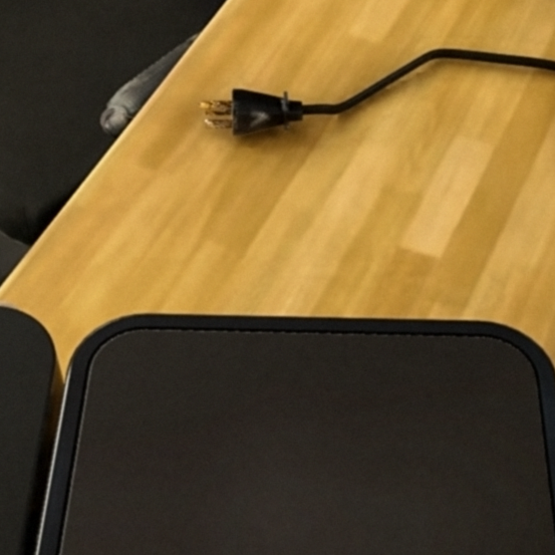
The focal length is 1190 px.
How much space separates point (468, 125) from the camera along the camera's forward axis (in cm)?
79.3

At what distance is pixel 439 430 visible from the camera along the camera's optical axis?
27.7 centimetres

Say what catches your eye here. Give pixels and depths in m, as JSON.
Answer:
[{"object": "black power plug cord", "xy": [252, 118], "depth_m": 0.772}]

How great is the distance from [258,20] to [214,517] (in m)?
0.65

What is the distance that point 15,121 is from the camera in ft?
3.75

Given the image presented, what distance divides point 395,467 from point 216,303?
17.03 inches

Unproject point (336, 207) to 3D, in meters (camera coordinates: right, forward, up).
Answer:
(0.037, 0.746, 0.044)

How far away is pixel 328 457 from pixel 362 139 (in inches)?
20.90

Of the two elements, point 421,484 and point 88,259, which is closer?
point 421,484

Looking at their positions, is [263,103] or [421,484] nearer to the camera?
[421,484]

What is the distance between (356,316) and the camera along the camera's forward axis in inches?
27.19

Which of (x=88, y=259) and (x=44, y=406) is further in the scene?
(x=88, y=259)

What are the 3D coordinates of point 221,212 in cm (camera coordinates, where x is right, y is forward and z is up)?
(-3.5, 74.4, 4.0)

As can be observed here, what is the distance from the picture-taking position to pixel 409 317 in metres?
0.69

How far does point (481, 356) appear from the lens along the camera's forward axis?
0.954 ft

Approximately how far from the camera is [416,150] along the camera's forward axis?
30.63 inches

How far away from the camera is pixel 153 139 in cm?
78.6

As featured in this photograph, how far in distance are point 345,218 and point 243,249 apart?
68 mm
